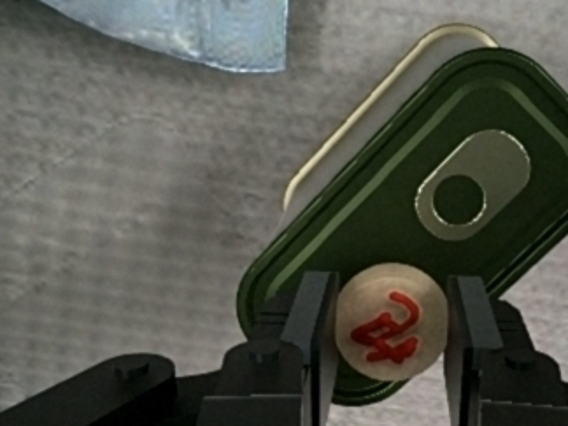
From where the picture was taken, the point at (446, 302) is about 152 millimeters away.
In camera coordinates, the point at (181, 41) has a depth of 223 millimeters.
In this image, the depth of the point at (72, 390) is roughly 108 millimeters.
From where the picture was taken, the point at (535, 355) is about 110 millimeters away.
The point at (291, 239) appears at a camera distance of 180 millimeters.
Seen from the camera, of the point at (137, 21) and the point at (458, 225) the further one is the point at (137, 21).
